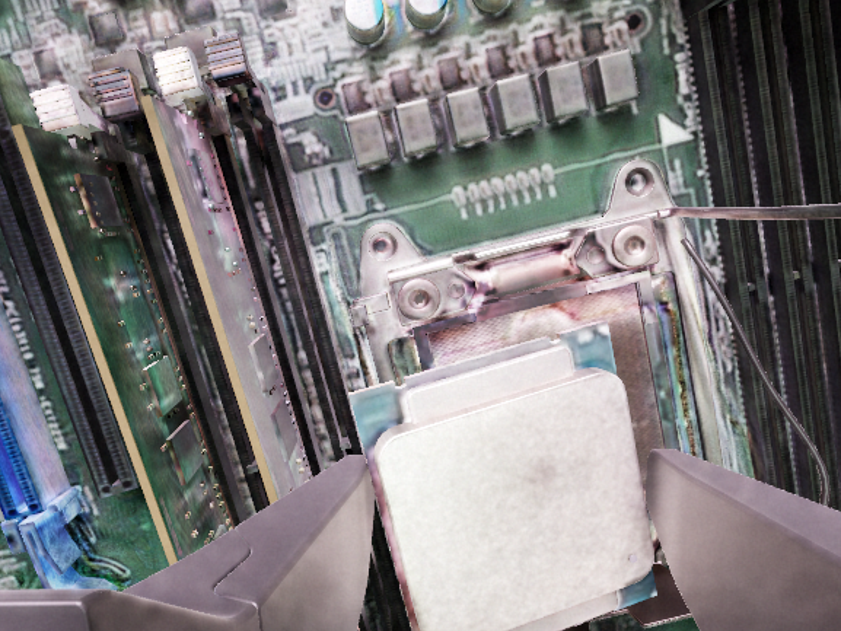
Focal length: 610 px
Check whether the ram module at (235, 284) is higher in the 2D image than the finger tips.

Yes.

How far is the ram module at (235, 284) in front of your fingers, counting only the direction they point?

The ram module at (235, 284) is 1.4 cm ahead.

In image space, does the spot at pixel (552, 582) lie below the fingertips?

Yes.

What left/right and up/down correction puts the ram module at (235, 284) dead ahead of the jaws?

Shift it 5.0 cm to the left and 3.2 cm up.

